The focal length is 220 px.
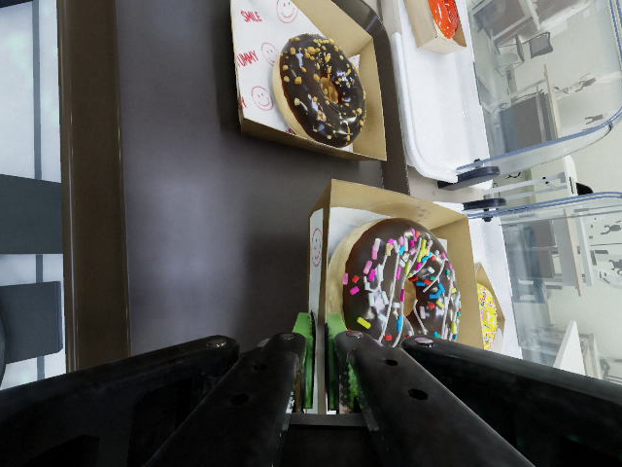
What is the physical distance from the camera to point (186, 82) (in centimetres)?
15.0

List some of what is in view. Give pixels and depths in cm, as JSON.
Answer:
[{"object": "brown cardboard box", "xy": [373, 148], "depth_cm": 22.2}, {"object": "chocolate donut", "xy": [328, 85], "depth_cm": 19.7}]

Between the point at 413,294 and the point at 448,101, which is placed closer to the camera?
the point at 413,294

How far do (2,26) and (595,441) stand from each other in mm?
416

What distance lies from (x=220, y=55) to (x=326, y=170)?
119 millimetres

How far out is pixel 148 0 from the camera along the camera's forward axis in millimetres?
142

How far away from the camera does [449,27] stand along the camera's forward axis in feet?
1.20

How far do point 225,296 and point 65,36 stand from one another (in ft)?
0.48

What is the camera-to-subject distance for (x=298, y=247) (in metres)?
0.18

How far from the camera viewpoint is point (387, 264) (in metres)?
0.11

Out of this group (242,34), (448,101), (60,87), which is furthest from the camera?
(448,101)

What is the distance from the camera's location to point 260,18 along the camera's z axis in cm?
18.3

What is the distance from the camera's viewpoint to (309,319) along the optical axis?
0.10 m

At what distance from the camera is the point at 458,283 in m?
0.16

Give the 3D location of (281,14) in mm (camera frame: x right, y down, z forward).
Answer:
(-24, -187, 189)

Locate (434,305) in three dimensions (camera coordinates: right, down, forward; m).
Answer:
(0.075, 0.044, 0.129)

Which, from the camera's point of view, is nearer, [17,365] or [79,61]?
[79,61]

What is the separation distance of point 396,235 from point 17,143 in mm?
321
